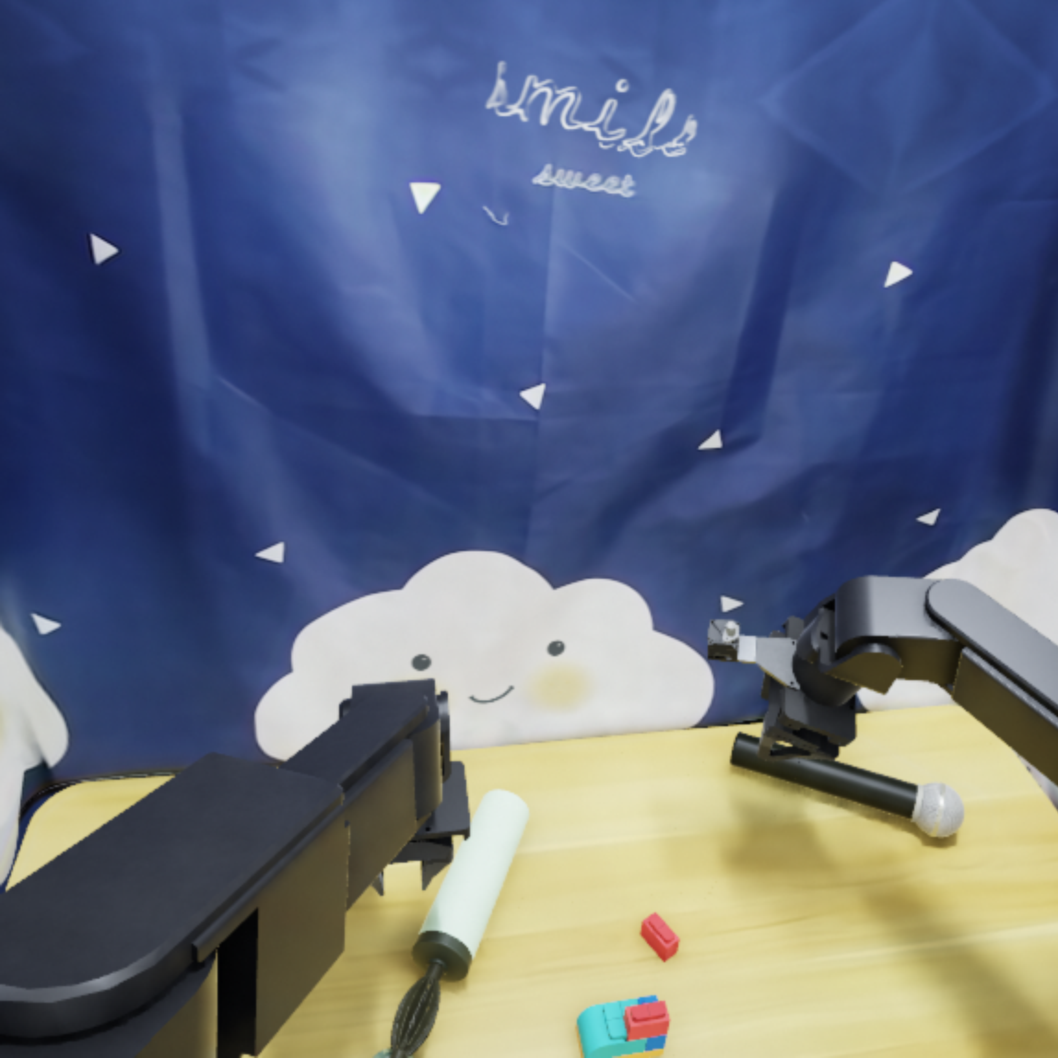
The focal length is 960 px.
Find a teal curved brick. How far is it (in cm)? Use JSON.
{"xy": [592, 1029], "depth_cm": 73.2}
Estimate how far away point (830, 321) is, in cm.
82.6
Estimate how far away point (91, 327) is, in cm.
71.6
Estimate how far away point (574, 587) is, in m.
0.910
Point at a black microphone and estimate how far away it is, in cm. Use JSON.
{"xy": [852, 784], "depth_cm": 95.2}
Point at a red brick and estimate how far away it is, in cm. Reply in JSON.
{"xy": [655, 1020], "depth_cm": 72.0}
